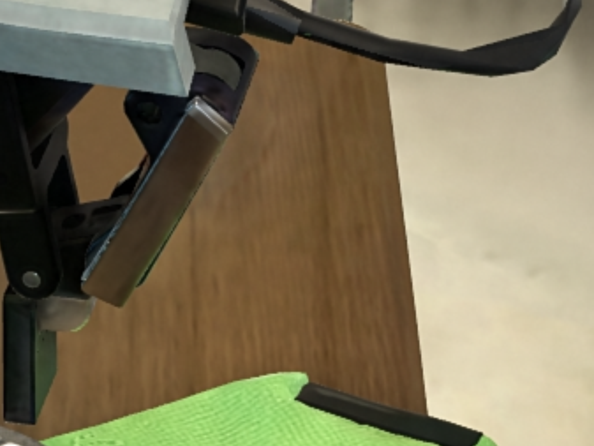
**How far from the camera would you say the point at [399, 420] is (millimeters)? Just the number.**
1092

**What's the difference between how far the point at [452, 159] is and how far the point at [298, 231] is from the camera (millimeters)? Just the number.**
1290

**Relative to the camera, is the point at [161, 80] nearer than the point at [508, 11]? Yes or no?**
yes

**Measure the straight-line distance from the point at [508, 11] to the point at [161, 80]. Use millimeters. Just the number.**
1824

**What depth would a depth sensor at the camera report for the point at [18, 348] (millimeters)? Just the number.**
937

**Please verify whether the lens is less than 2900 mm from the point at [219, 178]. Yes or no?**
yes

